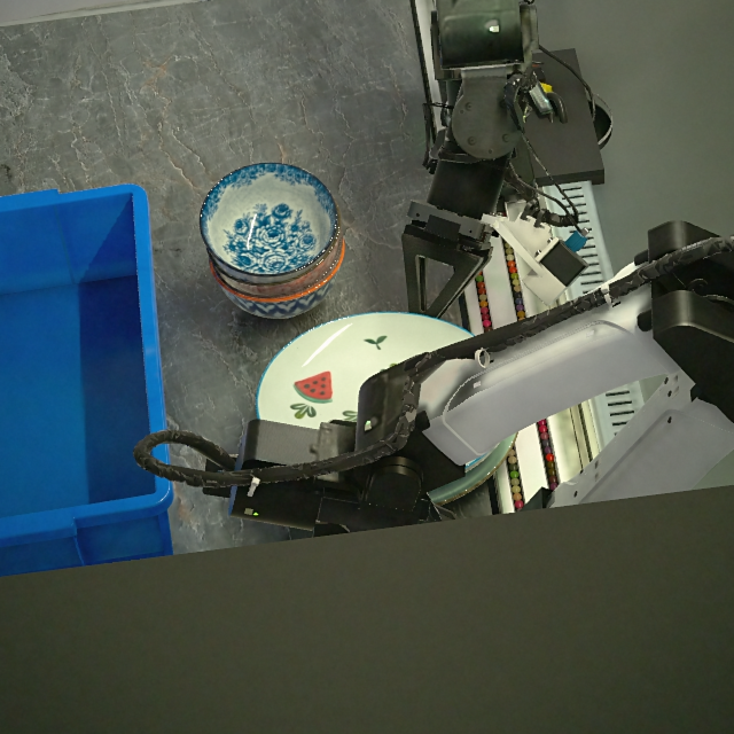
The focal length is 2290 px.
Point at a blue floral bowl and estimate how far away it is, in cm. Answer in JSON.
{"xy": [273, 243], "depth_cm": 197.2}
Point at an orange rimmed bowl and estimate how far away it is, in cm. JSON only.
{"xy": [256, 306], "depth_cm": 193.6}
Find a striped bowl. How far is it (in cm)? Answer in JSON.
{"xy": [223, 280], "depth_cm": 194.1}
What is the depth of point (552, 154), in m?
2.088
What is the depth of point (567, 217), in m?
1.876
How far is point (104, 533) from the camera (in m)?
1.769
